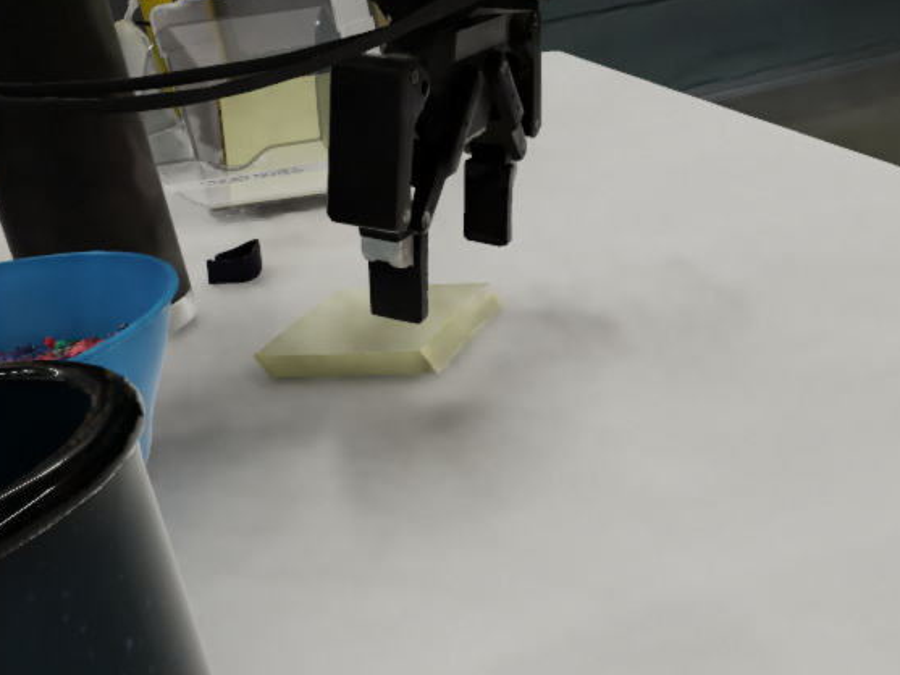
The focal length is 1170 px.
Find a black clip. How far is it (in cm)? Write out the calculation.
Location: (228, 272)
Edge pixels: (207, 266), (261, 259)
Size in the image = √((261 − 207)² + (266 − 259)²) = 54 px
Physical size ≈ 2.9 cm
Depth = focal length × physical size / size in the image = 1170 × 2.9 / 54 = 62.8 cm
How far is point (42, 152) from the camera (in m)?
0.509
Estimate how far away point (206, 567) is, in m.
0.349
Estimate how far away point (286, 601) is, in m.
0.325
